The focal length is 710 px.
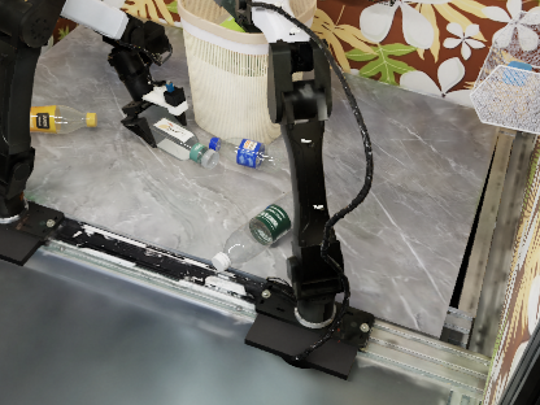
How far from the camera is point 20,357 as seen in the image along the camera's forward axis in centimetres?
116.8

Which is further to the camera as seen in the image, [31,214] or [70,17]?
[31,214]

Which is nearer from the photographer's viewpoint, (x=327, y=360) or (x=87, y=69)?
(x=327, y=360)

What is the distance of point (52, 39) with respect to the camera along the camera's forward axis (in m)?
1.87

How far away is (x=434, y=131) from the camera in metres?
1.63

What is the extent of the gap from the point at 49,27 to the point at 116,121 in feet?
1.42

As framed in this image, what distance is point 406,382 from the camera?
1.15 metres

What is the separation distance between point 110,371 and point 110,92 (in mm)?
753

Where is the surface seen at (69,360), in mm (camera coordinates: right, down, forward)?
(-318, 251, 1167)

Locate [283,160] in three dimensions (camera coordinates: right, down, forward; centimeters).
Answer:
(3.0, -9.1, 153.7)

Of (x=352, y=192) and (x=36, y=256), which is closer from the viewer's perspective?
(x=36, y=256)

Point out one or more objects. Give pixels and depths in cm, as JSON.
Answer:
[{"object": "clear plastic bottle", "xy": [175, 134], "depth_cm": 149.7}]

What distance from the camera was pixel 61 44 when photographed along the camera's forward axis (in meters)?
1.82

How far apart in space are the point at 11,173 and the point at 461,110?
1015mm

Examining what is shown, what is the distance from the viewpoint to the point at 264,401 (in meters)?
1.12

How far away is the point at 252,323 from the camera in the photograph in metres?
1.23

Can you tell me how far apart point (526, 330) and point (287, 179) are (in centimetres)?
78.4

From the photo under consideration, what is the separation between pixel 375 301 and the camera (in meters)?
1.27
